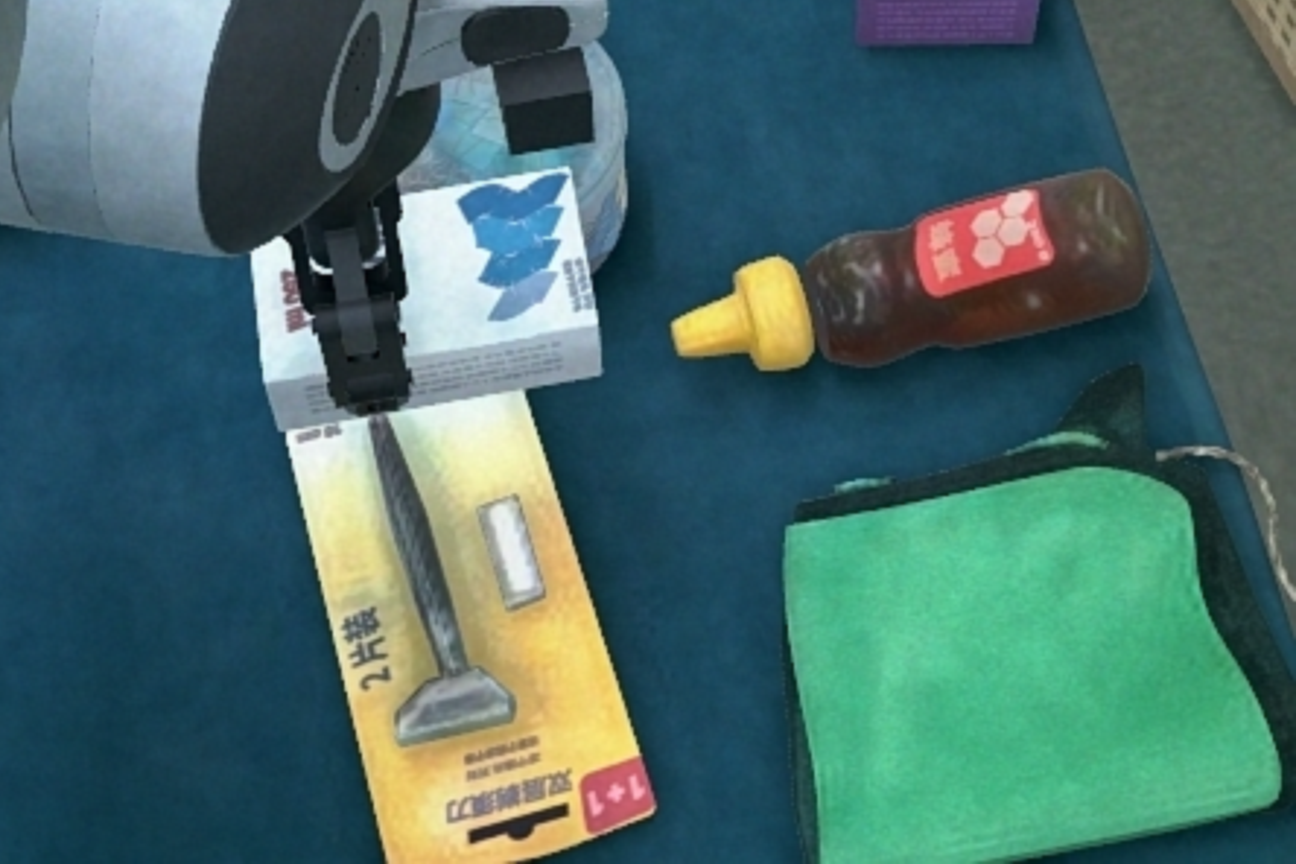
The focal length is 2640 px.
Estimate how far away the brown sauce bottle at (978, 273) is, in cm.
97.2
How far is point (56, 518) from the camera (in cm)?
100.3
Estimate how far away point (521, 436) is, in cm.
99.6
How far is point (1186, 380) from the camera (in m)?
0.992
